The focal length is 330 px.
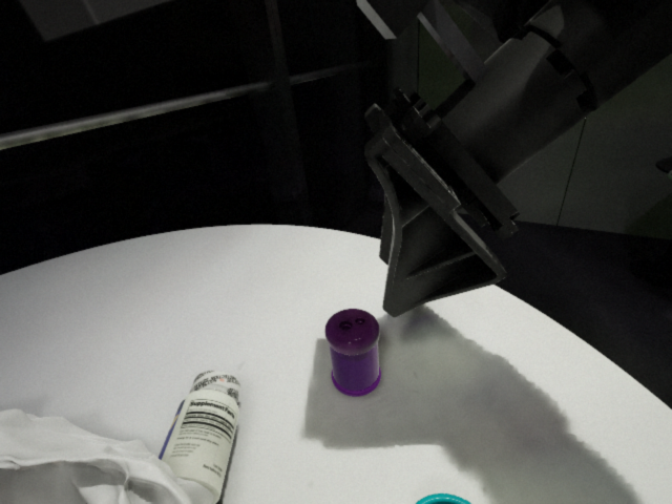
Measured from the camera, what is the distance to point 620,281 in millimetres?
1423

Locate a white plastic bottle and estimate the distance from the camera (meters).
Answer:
(207, 436), 0.225 meters

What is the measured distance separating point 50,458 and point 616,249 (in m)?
2.118

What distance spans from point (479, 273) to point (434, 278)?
26 millimetres

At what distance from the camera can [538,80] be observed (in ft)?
0.496

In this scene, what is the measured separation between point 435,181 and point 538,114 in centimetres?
6.1

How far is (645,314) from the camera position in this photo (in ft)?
4.120

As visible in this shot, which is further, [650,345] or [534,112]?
[650,345]

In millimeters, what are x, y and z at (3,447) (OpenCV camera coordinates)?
(-195, 115, 193)

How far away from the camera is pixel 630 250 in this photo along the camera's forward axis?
1.604 meters

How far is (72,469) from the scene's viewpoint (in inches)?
8.10

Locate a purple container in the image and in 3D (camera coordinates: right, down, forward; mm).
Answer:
(359, 378), at (20, 106, 276)

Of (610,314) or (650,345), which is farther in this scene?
(610,314)

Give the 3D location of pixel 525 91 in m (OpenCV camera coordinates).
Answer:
(0.089, -0.075, 0.154)

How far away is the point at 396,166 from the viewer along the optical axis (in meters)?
0.147

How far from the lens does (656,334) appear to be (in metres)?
1.173

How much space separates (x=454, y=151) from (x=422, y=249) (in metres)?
0.057

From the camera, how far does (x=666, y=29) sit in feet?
0.447

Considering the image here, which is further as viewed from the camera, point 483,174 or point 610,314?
point 610,314
